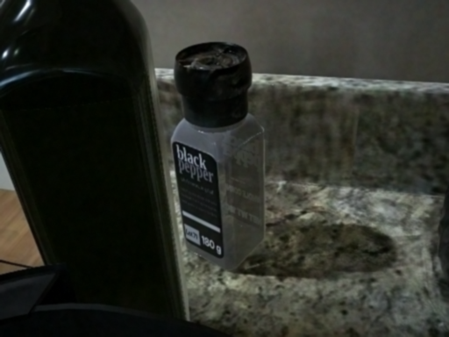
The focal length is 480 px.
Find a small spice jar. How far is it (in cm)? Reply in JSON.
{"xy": [220, 91], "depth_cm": 30.6}
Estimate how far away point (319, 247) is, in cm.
40.6
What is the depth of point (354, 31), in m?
0.402
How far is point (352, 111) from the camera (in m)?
0.422
